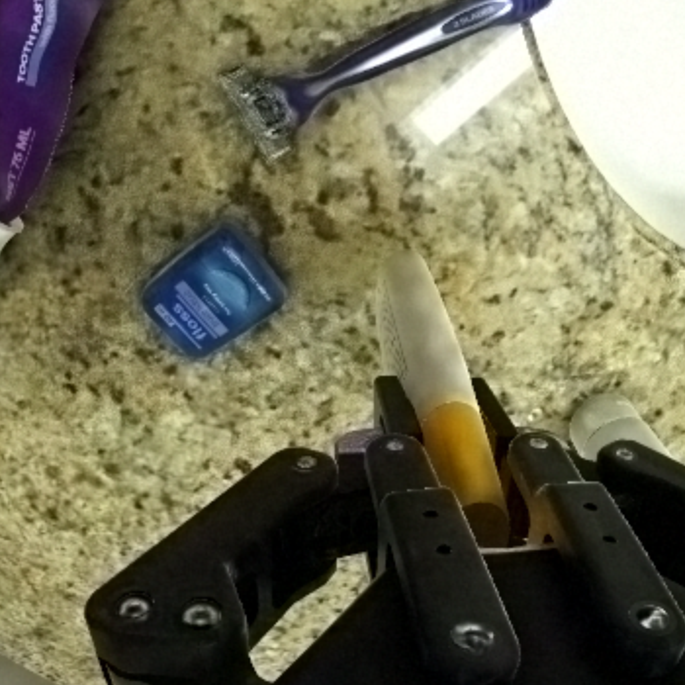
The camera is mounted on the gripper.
Query: Is the separation between the face lotion container located at (419,333) and the camera under 7 centimetres?
[A] No
[B] Yes
Result: A
Query: Find the real distance, not the image one, between the face lotion container located at (419,333) and the blue floss container located at (198,284).
[A] 11.4 centimetres
[B] 6.9 centimetres
Result: A
Query: Which lies at the greater depth: the blue floss container located at (198,284) or point (280,513)?
[A] point (280,513)
[B] the blue floss container located at (198,284)
Result: B
Query: Need the farther of point (595,531) and point (26,38) from the camera.
[A] point (26,38)
[B] point (595,531)
Result: A
